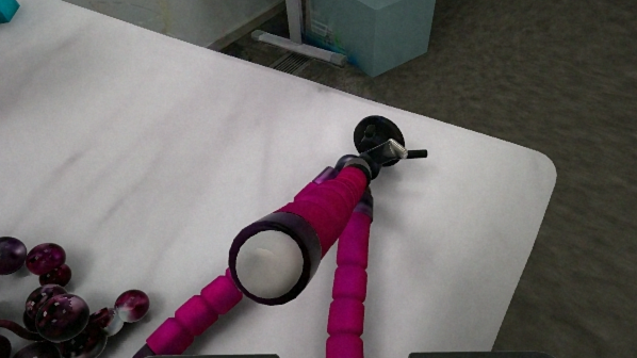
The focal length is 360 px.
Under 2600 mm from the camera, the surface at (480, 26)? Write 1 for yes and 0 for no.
1

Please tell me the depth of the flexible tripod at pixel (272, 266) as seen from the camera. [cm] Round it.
Approx. 6 cm.

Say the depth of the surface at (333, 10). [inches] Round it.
Approx. 60 in.

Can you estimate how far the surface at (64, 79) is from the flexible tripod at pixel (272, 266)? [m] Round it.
Approx. 0.35 m.

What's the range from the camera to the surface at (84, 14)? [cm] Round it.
Approx. 40 cm.

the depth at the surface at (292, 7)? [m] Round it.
Approx. 1.53 m.

